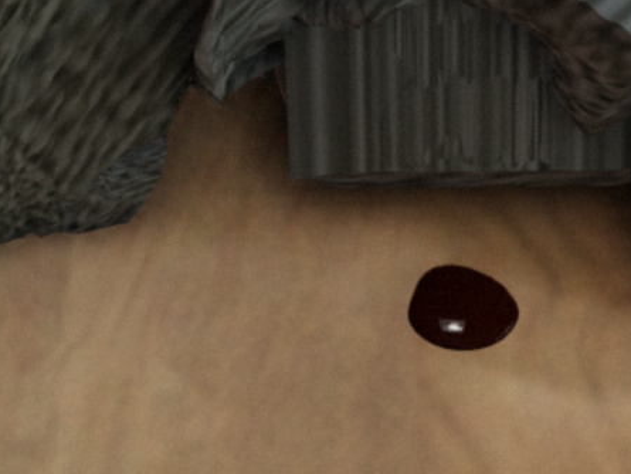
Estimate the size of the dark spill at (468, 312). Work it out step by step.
Real size ≈ 1.5 cm
Endpoints: (414, 289), (511, 331)
Size in pixels = √((511 − 414)² + (331 − 289)²) = 106 px
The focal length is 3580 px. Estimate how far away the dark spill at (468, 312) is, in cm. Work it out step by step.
Depth = focal length × real size / size in pixels = 3580 × 1.5 / 106 = 50.7 cm
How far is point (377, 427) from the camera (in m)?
0.50
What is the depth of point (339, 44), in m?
0.52
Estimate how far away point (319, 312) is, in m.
0.52
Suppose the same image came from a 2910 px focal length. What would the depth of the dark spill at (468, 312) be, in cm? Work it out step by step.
Depth = focal length × real size / size in pixels = 2910 × 1.5 / 106 = 41.2 cm
